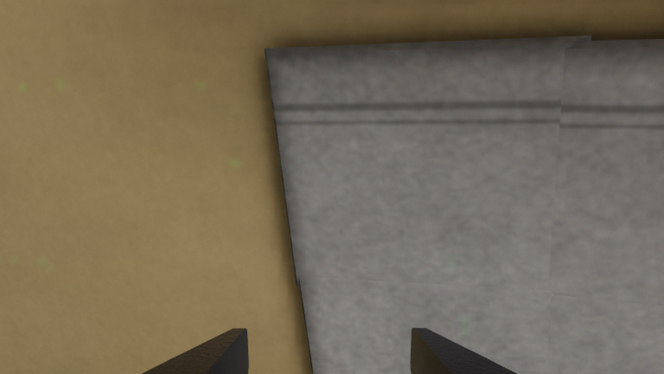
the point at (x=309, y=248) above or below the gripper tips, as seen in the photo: Above
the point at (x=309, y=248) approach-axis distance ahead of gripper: 5 centimeters
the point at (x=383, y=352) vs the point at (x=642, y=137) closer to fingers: The point at (x=383, y=352)
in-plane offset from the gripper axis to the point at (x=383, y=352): Right: 2 centimeters, then down: 3 centimeters
